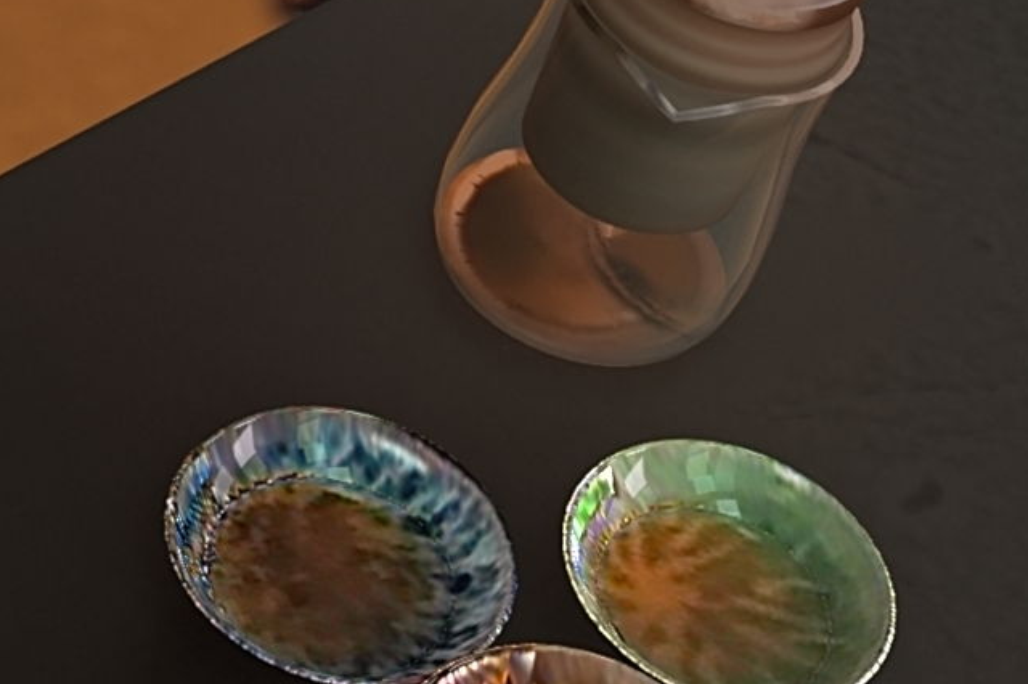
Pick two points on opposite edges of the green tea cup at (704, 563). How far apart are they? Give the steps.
Actual span ≈ 8.5 cm
Endpoints: (578, 486), (876, 669)
Apparent span = √((876 − 578)² + (669 − 486)²) = 350 px
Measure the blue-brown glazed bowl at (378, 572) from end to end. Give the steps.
Actual span ≈ 8.5 cm
Endpoints: (168, 493), (512, 607)
Apparent span = √((512 − 168)² + (607 − 493)²) = 362 px
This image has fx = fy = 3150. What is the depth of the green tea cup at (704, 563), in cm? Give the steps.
Depth = focal length × actual span ÷ apparent span = 3150 × 8.5 ÷ 350 = 76.5 cm
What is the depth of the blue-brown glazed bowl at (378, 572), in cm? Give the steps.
Depth = focal length × actual span ÷ apparent span = 3150 × 8.5 ÷ 362 = 74.0 cm
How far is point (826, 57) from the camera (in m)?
0.788
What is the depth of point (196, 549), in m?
0.738
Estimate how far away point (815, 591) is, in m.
0.788
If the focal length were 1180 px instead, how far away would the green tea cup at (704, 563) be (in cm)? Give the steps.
Depth = focal length × actual span ÷ apparent span = 1180 × 8.5 ÷ 350 = 28.7 cm
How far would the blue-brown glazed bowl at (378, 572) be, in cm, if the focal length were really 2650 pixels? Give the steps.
Depth = focal length × actual span ÷ apparent span = 2650 × 8.5 ÷ 362 = 62.2 cm
